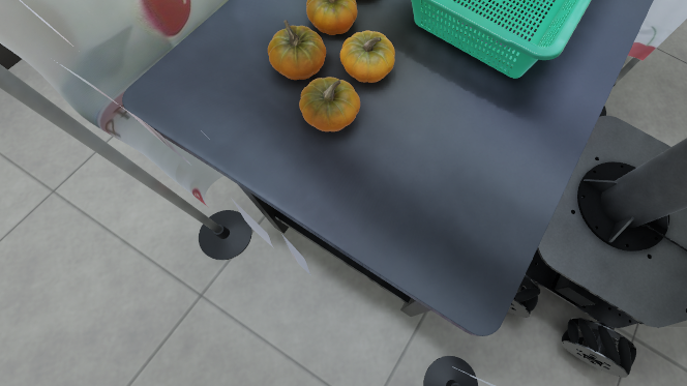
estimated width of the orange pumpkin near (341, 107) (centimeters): 8.1
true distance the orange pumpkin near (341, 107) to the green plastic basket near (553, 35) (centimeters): 32.7
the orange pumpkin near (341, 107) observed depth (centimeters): 50.4
